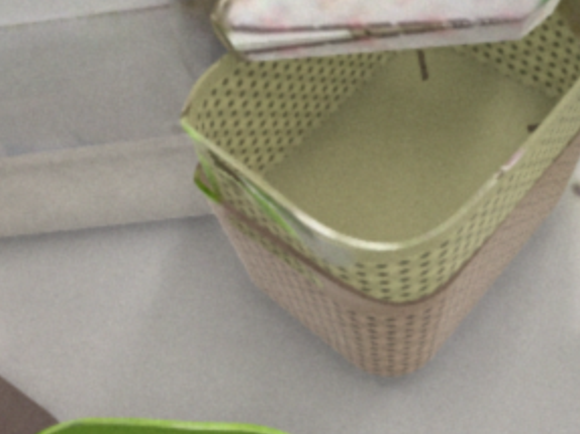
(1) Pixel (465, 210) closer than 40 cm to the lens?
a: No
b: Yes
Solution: b
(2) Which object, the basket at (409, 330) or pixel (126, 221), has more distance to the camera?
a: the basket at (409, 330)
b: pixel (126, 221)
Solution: b
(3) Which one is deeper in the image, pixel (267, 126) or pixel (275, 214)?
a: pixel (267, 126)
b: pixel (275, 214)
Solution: a
